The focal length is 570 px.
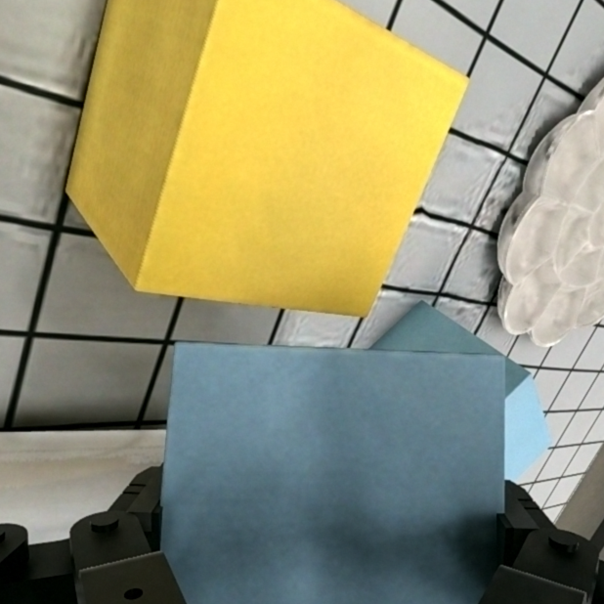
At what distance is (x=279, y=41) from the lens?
0.377 ft

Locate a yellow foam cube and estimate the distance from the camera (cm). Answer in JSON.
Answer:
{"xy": [270, 79], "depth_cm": 11.8}

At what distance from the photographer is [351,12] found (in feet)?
0.395

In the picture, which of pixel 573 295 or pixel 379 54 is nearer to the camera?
pixel 379 54

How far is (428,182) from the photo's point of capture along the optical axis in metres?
0.256

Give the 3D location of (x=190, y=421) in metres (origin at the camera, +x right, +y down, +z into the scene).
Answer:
(-0.023, 0.025, 0.117)

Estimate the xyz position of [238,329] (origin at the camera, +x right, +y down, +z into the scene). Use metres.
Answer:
(-0.026, 0.012, 0.237)

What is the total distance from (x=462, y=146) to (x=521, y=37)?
5.1 cm

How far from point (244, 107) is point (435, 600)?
0.352 feet

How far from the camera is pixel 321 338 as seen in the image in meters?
0.265

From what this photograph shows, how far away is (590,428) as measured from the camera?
0.505m

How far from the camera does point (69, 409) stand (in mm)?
210

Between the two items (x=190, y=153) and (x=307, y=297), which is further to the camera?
(x=307, y=297)

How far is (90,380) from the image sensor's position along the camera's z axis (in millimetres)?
209

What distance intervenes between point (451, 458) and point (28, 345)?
144 millimetres

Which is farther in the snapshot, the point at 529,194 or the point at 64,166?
the point at 529,194

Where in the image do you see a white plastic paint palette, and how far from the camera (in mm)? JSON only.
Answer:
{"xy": [567, 228], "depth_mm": 319}

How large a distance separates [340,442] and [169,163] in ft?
0.218

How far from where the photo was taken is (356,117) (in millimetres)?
133
